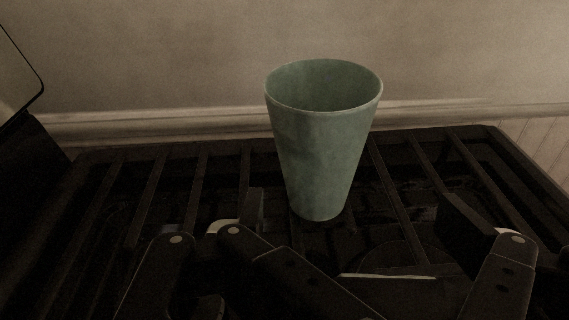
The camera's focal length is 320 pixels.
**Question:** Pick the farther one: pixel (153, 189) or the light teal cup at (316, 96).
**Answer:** Pixel (153, 189)

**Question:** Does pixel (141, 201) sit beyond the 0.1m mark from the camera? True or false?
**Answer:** True

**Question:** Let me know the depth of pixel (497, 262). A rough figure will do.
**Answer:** 0.09m

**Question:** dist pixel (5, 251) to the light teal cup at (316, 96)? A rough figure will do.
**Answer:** 0.32m

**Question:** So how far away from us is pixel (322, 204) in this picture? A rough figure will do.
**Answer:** 0.28m

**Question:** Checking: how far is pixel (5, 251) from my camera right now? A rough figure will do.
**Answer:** 0.30m

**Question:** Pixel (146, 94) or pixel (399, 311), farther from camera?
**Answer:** Pixel (146, 94)

